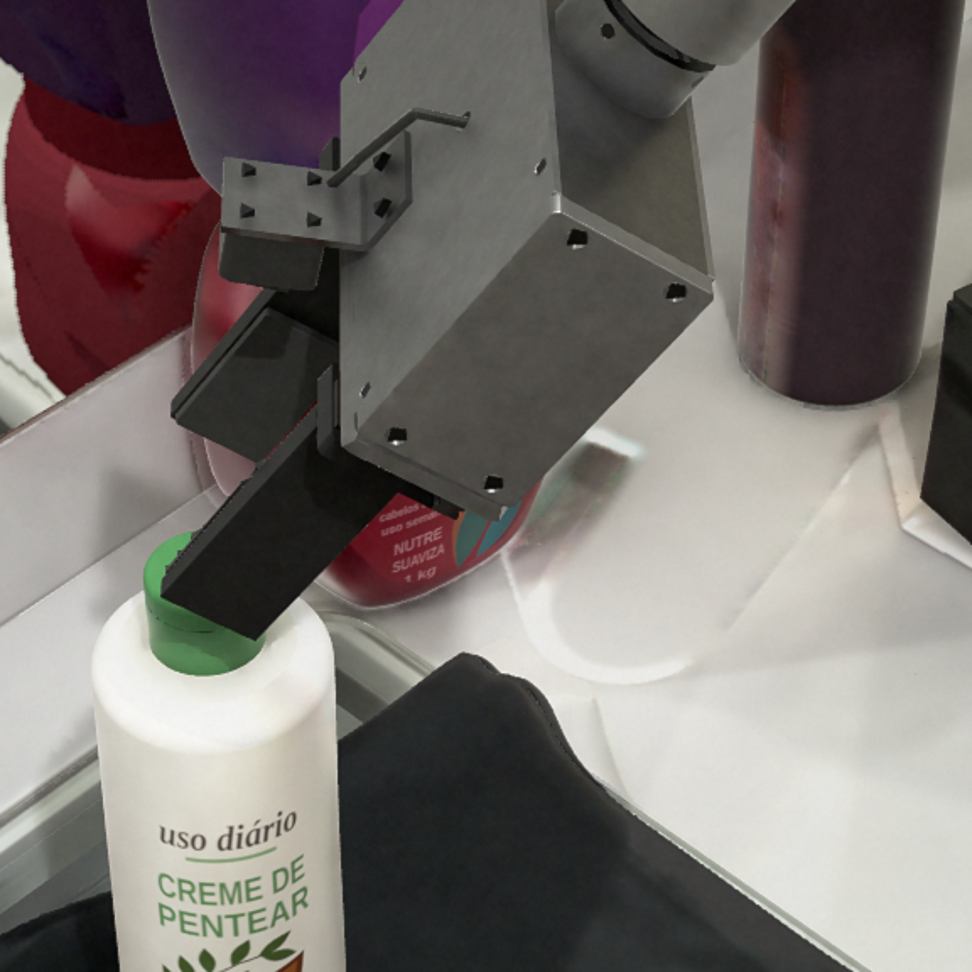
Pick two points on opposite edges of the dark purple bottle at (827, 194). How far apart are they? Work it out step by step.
Physical size ≈ 6.9 cm
Endpoints: (749, 185), (939, 209)
Size in the image = sqrt((939 - 749)^2 + (209 - 185)^2) = 192 px
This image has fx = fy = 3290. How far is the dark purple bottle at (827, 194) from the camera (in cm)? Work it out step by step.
Depth = focal length * physical size / size in the image = 3290 * 6.9 / 192 = 118.2 cm
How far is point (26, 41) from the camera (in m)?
1.02
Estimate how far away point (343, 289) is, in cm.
78.6
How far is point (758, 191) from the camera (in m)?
1.20
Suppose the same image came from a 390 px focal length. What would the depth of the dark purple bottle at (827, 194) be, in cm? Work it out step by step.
Depth = focal length * physical size / size in the image = 390 * 6.9 / 192 = 14.0 cm
